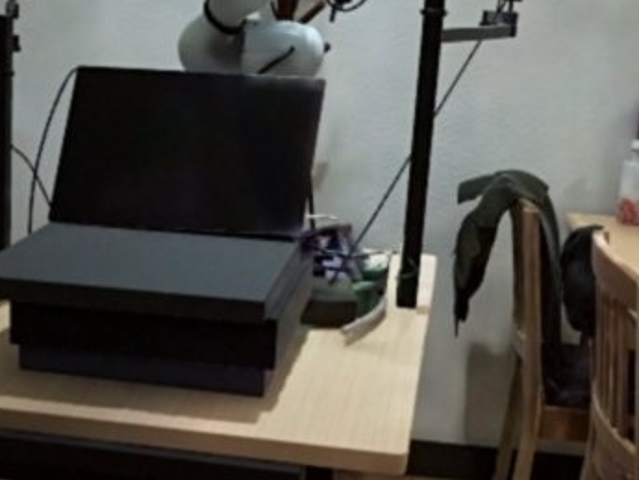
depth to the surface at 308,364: 1.5 m.
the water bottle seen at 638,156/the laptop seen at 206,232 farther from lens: The water bottle.
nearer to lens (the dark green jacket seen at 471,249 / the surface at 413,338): The surface at 413,338.
